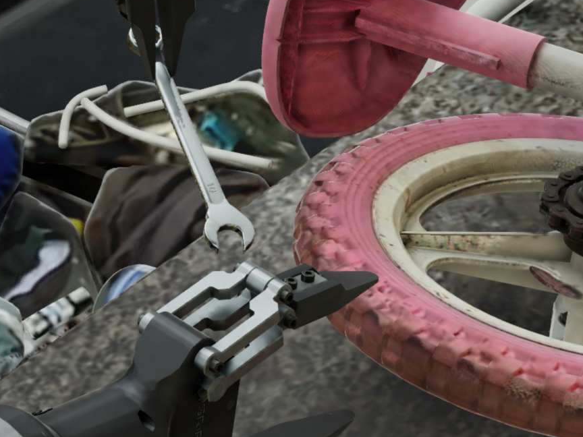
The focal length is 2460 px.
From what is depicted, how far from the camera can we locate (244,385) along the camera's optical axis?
1.345 m

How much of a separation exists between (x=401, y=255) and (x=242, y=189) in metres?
1.359

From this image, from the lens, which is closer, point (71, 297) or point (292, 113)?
point (292, 113)

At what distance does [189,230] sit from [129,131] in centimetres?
14.5

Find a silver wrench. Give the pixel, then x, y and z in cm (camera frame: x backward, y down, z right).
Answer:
(225, 217), at (-115.1, 0.0, -3.1)

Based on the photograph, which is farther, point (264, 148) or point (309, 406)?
point (264, 148)

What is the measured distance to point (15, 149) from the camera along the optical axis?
8.108 ft

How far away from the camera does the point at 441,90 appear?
1541 millimetres

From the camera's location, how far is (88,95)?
253.9 centimetres

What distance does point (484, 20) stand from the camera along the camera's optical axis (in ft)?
4.303

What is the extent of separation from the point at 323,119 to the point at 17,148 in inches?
46.21

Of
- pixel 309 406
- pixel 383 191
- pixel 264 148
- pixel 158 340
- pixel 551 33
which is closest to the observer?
pixel 158 340

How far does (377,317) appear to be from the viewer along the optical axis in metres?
1.022

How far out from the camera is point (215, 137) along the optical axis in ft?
8.186

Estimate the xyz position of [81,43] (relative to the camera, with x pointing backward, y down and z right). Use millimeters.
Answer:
(-2845, -203, -243)

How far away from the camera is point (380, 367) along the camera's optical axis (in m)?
1.348

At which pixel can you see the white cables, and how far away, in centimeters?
[127,131], 247.8 centimeters

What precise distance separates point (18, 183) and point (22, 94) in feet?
1.106

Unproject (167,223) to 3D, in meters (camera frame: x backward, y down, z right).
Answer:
(-2.404, 0.005, -0.122)
